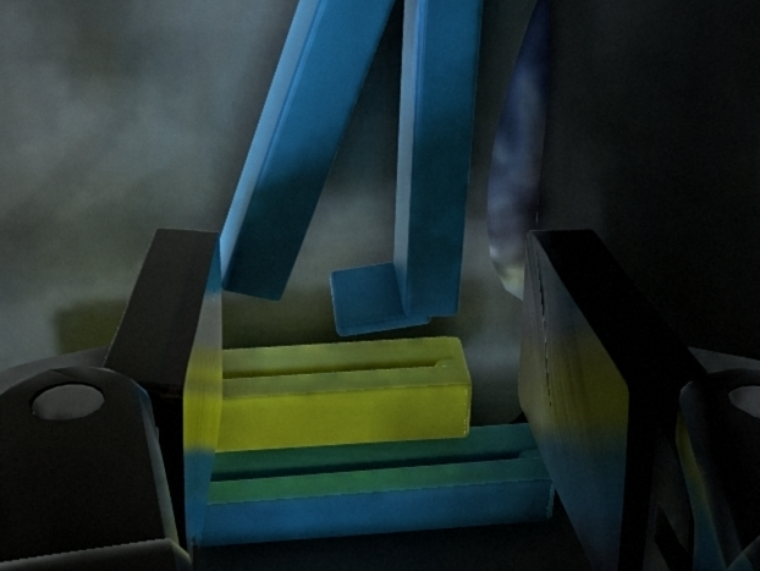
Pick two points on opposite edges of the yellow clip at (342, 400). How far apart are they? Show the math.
Actual size ≈ 1.3 cm
Endpoints: (338, 343), (345, 443)
Apparent size = √((345 − 338)² + (443 − 343)²) = 100 px
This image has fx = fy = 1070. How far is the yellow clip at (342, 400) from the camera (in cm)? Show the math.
Depth = focal length × actual size ÷ apparent size = 1070 × 1.3 ÷ 100 = 13.9 cm
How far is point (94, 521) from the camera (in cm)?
6.2
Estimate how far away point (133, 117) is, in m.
0.133
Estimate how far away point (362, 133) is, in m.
0.135
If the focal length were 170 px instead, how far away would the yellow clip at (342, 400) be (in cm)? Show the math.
Depth = focal length × actual size ÷ apparent size = 170 × 1.3 ÷ 100 = 2.2 cm
